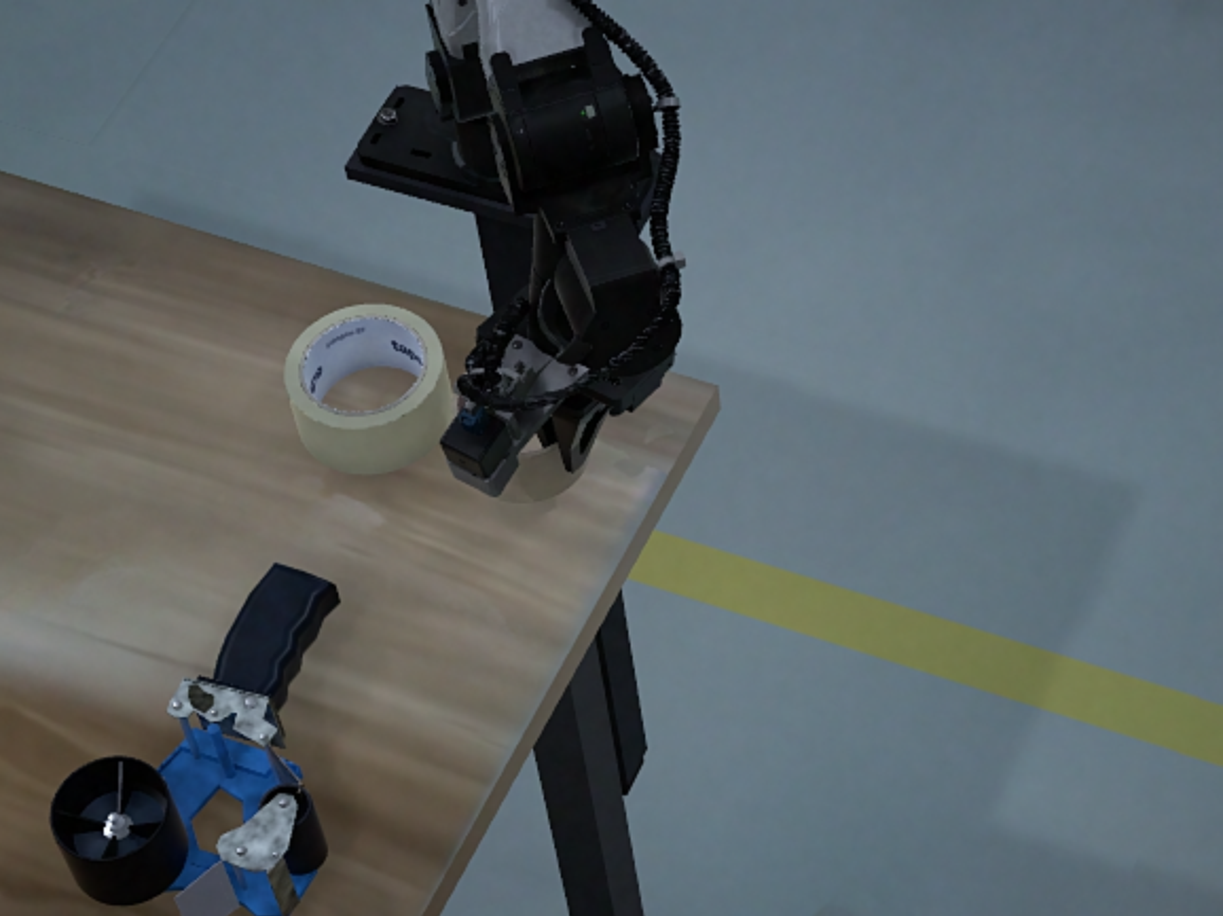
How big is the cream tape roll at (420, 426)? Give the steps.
Actual size: about 11.2 cm
Edge pixels: (346, 307), (393, 471)
Size in pixels = sqrt((393 - 346)^2 + (471 - 307)^2) = 171 px
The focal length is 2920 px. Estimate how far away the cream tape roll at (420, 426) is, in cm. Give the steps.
Distance = focal length * actual size / size in pixels = 2920 * 11.2 / 171 = 191.3 cm
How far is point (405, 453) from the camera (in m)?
1.83
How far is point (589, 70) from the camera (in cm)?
157.4
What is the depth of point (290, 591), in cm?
172.7
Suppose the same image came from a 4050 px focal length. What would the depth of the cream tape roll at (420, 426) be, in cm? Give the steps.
Distance = focal length * actual size / size in pixels = 4050 * 11.2 / 171 = 265.3 cm
